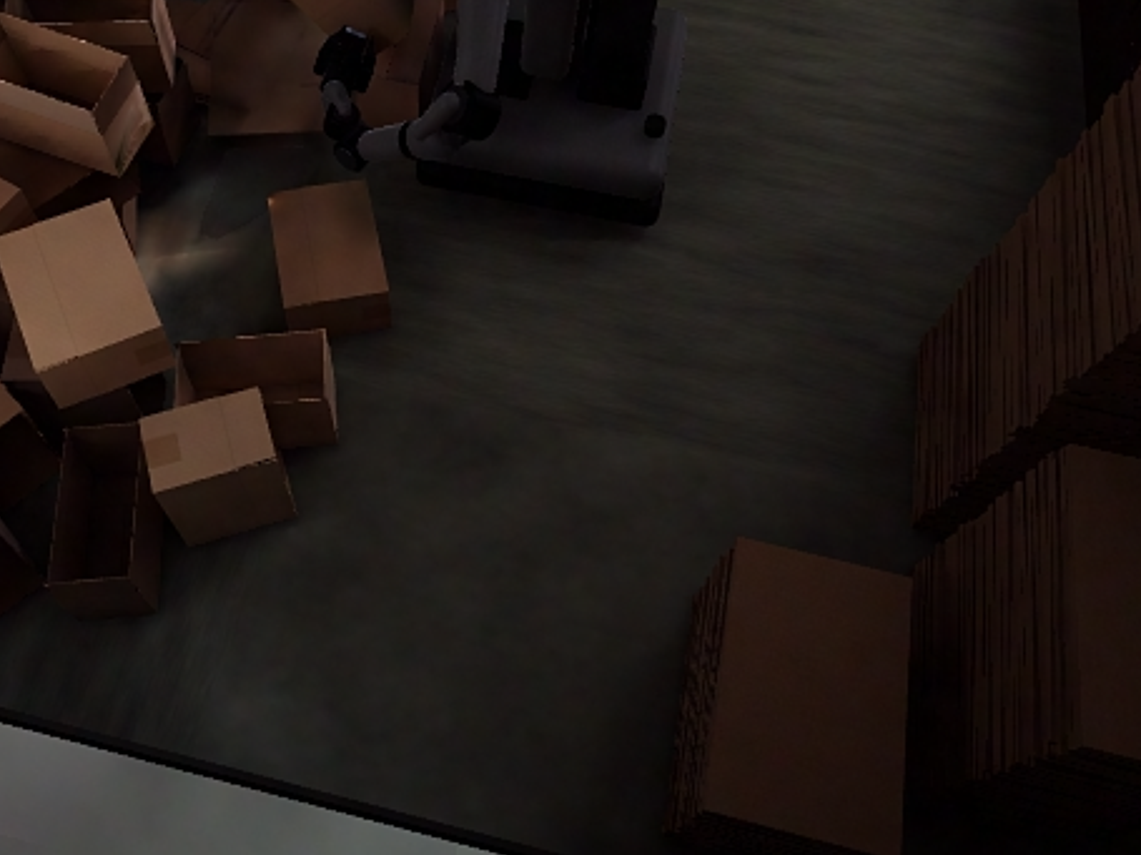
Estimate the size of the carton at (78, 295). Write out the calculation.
True size ≈ 28.6 cm
Edge pixels: (49, 218), (113, 388)
Size in the image = √((113 − 49)² + (388 − 218)²) = 182 px
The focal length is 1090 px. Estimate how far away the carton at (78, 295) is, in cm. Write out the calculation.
Depth = focal length × true size ÷ size in the image = 1090 × 28.6 ÷ 182 = 171.3 cm
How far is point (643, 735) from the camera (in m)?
1.720
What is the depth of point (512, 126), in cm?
209.1
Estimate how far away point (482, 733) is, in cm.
171.6
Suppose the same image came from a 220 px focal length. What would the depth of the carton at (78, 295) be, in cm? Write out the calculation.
Depth = focal length × true size ÷ size in the image = 220 × 28.6 ÷ 182 = 34.6 cm
